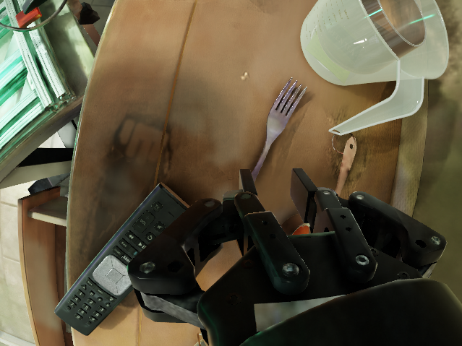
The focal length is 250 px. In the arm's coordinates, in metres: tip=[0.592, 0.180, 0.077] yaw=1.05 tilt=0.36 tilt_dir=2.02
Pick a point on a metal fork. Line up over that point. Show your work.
Metal fork: pixel (280, 120)
Spot straight below the gripper: (240, 172)
Error right in the picture ≈ 0.044 m
Error up in the picture ≈ 0.050 m
Picture right, in the arm's axes = (cos(yaw), sin(yaw)) = (cos(1.05), sin(1.05)) = (0.498, 0.867)
Picture up, in the arm's axes = (-sin(yaw), cos(yaw)) = (-0.867, 0.498)
Move = error right × picture right + error up × picture up = 0.044 × (0.498, 0.867) + 0.050 × (-0.867, 0.498) = (-0.021, 0.063) m
New position = tip + move = (0.592, 0.180) + (-0.021, 0.063) = (0.571, 0.243) m
Distance to move = √((-0.021)² + 0.063²) = 0.066 m
Lined up before moving (within 0.02 m)? 0.066 ≥ 0.02, so no
